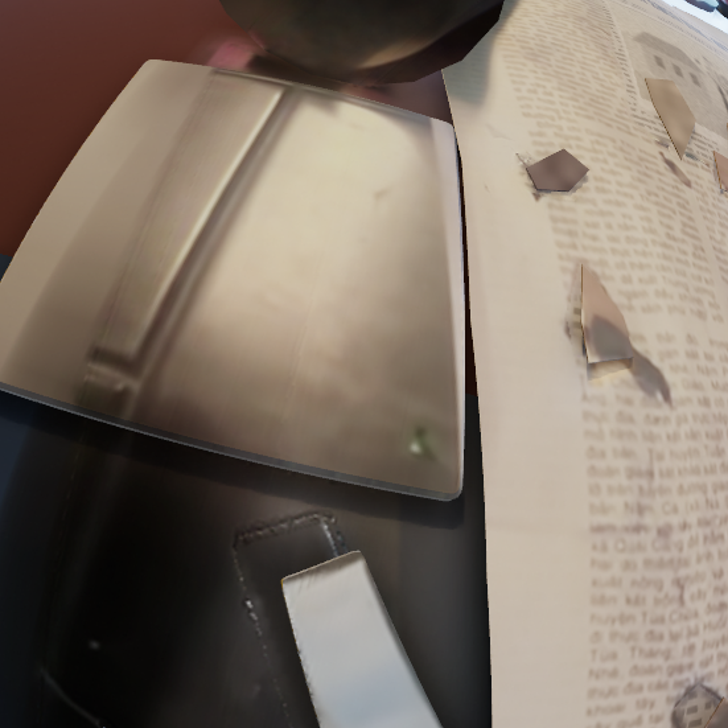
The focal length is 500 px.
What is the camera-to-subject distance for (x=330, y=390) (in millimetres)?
93

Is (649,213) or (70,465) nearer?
(70,465)

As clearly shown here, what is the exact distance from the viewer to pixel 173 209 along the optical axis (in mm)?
103

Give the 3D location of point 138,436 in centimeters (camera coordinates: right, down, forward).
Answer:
(-4.4, 1.4, 8.8)

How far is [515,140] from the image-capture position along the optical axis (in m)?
0.130

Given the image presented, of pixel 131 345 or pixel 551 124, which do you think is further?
pixel 551 124

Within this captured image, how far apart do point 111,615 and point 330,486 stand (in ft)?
0.162

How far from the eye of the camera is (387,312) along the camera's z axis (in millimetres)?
103

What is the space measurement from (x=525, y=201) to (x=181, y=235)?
8.6 centimetres

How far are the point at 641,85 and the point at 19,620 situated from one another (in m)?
0.243

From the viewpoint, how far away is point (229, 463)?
9.0 centimetres

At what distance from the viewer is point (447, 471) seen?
92 millimetres

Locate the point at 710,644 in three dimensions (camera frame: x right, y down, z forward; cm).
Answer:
(7.9, 6.3, 8.0)

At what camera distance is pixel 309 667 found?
7.4 cm

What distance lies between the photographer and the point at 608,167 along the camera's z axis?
0.129 metres

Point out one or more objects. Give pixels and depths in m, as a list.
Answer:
- flat rectangular plate (188, 328): 0.092 m

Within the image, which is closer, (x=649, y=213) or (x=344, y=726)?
(x=344, y=726)

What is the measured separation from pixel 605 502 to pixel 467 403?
0.037 m
